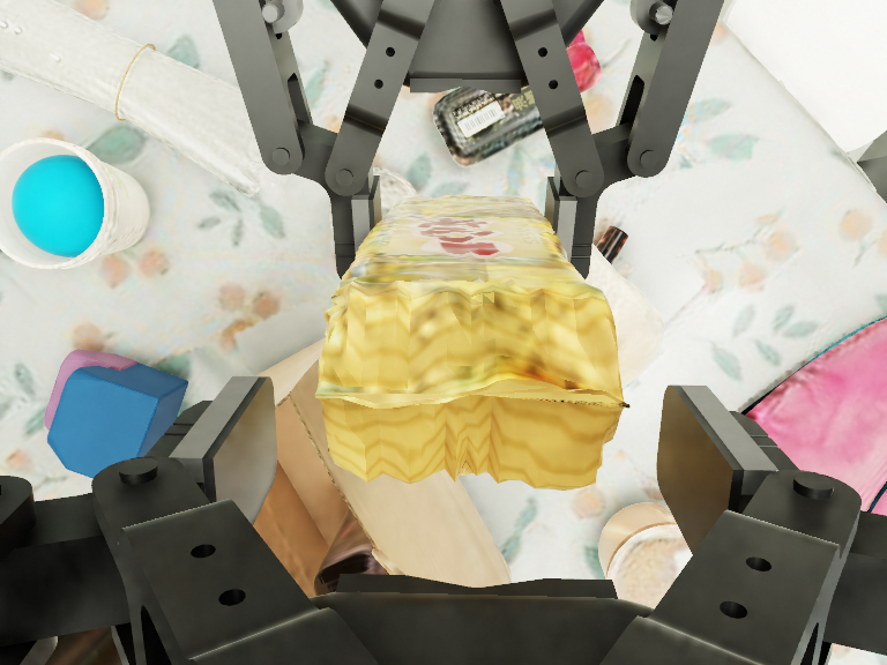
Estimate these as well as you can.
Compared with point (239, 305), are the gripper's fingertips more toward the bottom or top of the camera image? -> Bottom.
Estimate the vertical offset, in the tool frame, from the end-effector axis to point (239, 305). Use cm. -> Down: 7.8 cm.
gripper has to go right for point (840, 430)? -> Yes.
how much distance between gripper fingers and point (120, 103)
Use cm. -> Approx. 41.6 cm.
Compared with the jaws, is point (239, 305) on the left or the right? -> Left.
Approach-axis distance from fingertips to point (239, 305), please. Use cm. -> Approx. 36.4 cm.
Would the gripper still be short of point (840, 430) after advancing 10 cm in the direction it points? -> Yes.
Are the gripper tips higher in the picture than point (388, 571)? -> Yes.
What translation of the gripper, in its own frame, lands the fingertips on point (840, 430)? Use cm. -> Right: 24.7 cm / down: 14.8 cm / forward: 32.0 cm.
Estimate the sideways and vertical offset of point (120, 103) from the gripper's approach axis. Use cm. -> Left: 21.1 cm / up: 5.4 cm.
